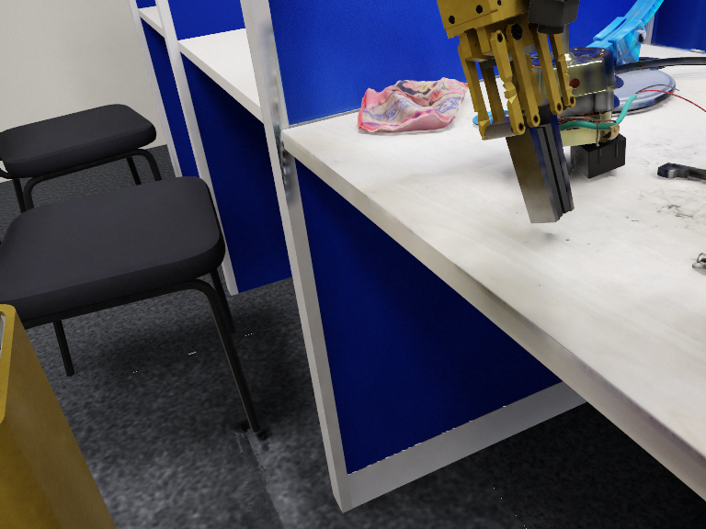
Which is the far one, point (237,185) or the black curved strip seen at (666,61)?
Point (237,185)
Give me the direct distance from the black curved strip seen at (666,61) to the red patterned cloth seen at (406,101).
1.1 ft
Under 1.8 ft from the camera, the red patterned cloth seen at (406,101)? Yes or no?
No
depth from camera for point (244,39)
4.7 ft
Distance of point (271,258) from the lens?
6.2 ft
